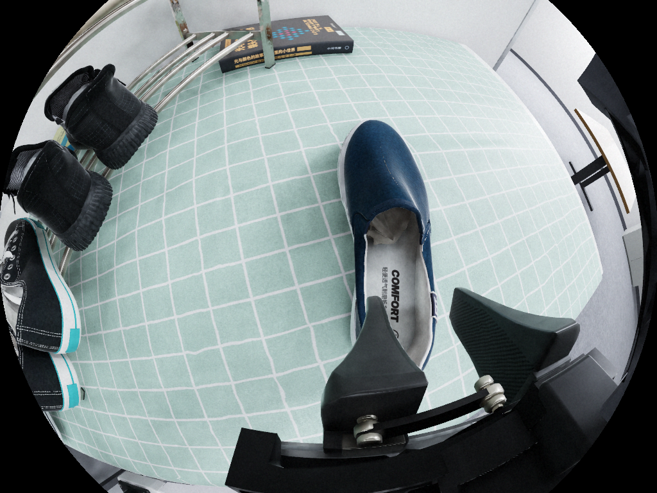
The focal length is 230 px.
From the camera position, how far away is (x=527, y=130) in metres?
0.333

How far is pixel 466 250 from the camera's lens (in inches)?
9.43

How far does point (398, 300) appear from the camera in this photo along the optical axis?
0.198 metres

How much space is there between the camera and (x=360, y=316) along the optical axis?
0.500 feet

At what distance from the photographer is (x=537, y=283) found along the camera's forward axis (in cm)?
23.5

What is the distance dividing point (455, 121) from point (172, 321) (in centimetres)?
49.7

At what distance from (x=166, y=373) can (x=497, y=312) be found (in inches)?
11.63

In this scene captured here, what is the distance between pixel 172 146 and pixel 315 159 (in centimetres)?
21.8

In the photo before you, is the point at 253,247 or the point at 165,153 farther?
the point at 165,153

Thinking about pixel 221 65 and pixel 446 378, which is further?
pixel 221 65

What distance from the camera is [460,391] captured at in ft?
0.637

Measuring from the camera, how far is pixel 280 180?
0.246 m

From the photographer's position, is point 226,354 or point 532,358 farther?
point 226,354

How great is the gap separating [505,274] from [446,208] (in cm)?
12.2

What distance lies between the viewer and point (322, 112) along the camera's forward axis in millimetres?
282

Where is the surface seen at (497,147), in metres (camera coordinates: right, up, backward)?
(0.292, 0.170, -0.292)

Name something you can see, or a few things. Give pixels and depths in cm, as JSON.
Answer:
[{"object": "metal shoe rack", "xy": [266, 27], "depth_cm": 22.7}, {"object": "black sneaker", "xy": [113, 137], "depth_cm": 13.1}, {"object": "black book", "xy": [331, 34], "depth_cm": 31.1}]

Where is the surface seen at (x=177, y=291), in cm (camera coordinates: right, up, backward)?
(-16.5, -4.9, -20.7)
